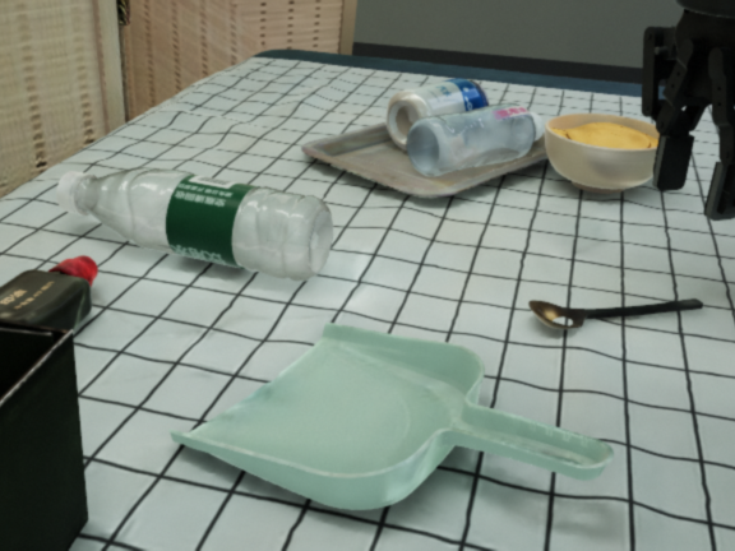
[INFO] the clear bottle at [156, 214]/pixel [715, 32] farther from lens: clear bottle at [156, 214]
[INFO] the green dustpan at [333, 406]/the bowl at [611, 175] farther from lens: bowl
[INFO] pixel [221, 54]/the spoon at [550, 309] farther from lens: pixel [221, 54]
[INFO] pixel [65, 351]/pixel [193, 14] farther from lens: pixel [193, 14]
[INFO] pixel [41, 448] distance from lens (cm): 32.7
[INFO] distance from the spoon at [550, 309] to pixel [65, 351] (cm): 34.2
